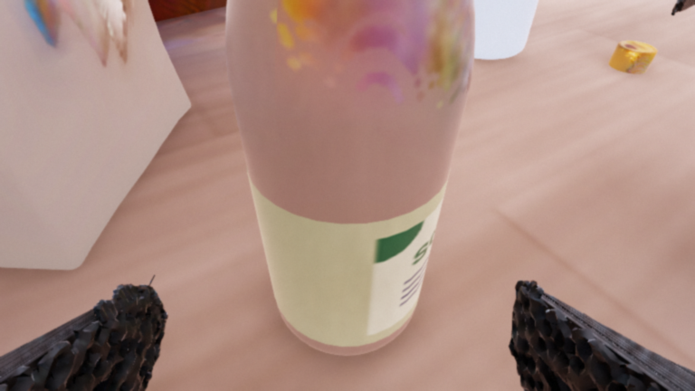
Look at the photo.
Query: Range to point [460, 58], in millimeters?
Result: 79 mm
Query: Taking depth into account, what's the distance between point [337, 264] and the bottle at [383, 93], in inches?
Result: 2.1 in
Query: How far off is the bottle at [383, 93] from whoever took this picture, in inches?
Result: 2.9 in
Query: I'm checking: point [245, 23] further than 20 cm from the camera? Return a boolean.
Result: false
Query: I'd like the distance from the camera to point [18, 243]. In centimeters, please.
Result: 16.8 cm
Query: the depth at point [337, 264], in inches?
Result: 4.2 in
